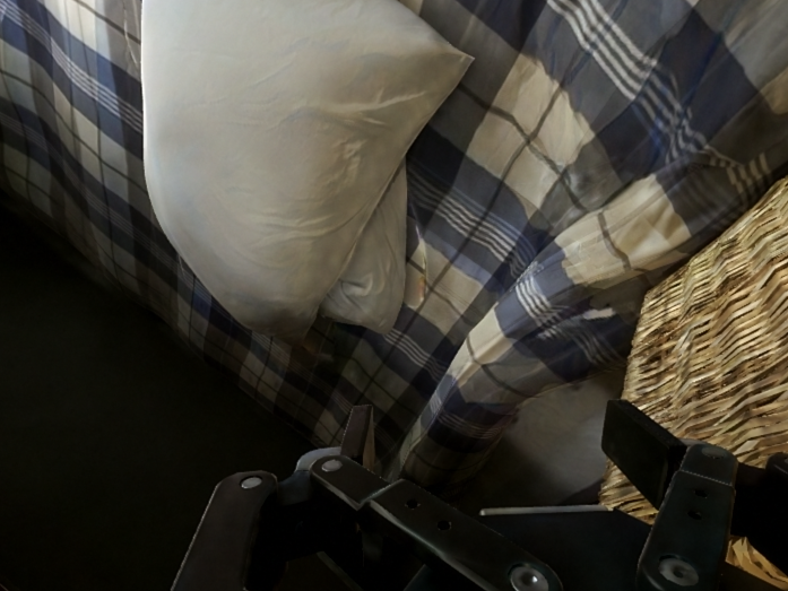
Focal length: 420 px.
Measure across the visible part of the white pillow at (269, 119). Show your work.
Actual span ≈ 41.8 cm
Endpoints: (141, 42), (385, 189)
Apparent span = √((385 - 141)² + (189 - 42)²) = 285 px
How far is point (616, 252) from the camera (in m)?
0.630
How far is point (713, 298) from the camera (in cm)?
48.3
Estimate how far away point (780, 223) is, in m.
0.470
